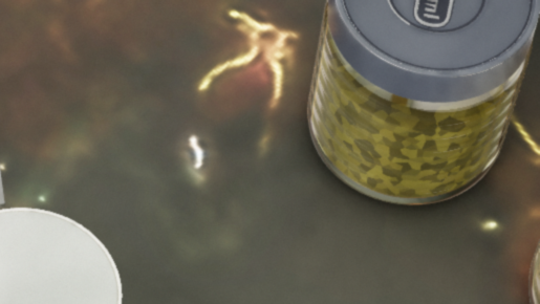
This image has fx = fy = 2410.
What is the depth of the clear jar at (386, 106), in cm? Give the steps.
Real size ≈ 8.8 cm
Edges: (310, 91), (507, 131)
Size in pixels = √((507 - 310)² + (131 - 91)²) = 201 px
Depth = focal length × real size / size in pixels = 2410 × 8.8 / 201 = 105.5 cm
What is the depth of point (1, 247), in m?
0.916
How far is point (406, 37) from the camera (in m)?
1.001
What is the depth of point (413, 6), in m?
1.009
